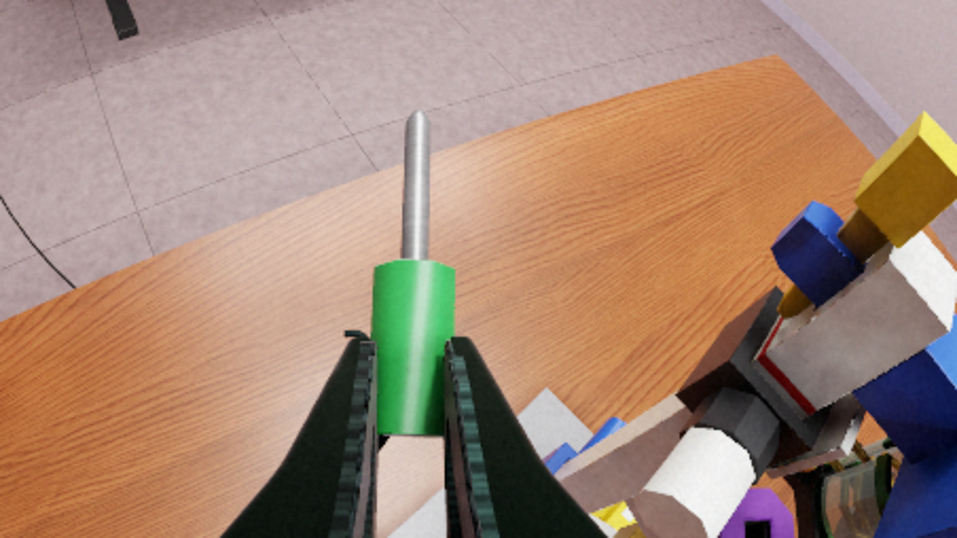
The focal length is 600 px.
- I need the approach-axis distance from the fingertips to the black bracket at pixel (759, 426). (in inches) Answer in JSON.
- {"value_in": 0.5}
- I need the approach-axis distance from the fingertips to the yellow block at pixel (896, 204). (in inches) Answer in JSON.
- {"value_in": 0.8}
- I need the approach-axis distance from the fingertips to the long grey beam at pixel (854, 335). (in inches) Answer in JSON.
- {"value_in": 0.6}
- Based on this wrist cam shot, is the long grey beam at pixel (854, 335) left of where the TCP is now? Answer in JSON.
- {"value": false}
- The yellow block at pixel (896, 204) - right of the hand or not? Answer in JSON.
- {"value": true}
